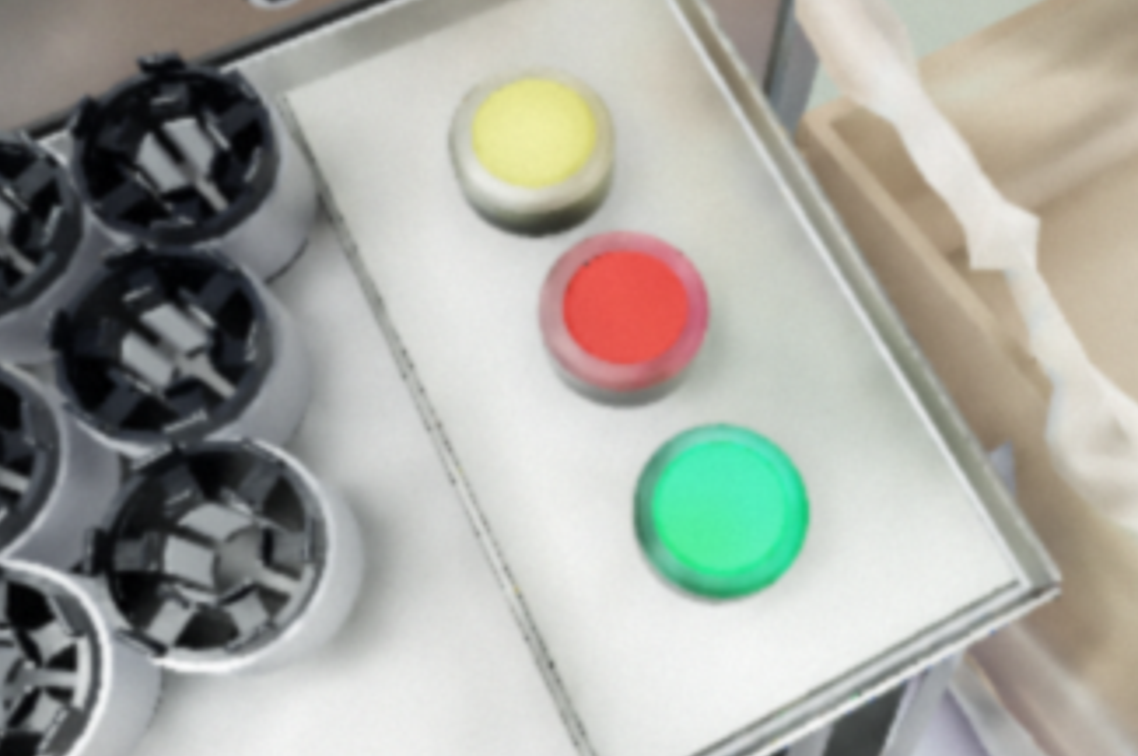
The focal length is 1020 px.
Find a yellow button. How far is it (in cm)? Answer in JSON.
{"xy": [537, 152], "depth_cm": 18.3}
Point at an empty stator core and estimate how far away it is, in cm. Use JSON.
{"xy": [264, 183], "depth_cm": 17.0}
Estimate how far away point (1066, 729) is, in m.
0.258
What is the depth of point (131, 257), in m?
0.163
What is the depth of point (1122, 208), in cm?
34.8
